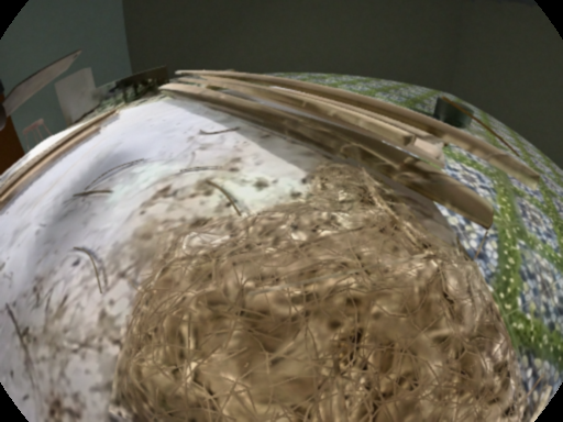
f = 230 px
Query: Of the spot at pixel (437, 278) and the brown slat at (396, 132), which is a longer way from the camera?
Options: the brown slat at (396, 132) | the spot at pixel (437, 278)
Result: the brown slat at (396, 132)
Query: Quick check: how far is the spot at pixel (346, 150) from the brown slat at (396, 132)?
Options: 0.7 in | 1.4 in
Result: 1.4 in
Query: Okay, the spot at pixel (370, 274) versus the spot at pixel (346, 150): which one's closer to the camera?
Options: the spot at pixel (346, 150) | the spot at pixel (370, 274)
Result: the spot at pixel (370, 274)
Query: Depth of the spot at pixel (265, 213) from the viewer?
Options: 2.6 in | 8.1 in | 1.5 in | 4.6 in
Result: 4.6 in
